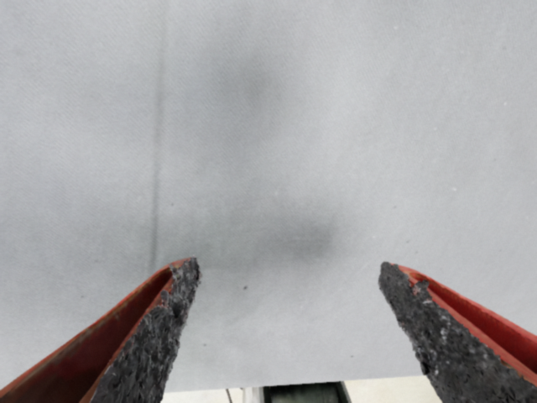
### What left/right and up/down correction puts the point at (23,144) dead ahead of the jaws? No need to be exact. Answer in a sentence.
To line the gripper up with the point at (23,144), it should move 4in left and 2in up.

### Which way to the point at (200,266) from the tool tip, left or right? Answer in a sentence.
The point at (200,266) lies to the gripper's left.

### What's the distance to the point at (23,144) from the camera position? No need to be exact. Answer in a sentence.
The point at (23,144) lies at roughly 3in from the camera.

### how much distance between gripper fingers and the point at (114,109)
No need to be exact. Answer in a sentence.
The straight-line distance between the gripper tips and the point at (114,109) is 4in.

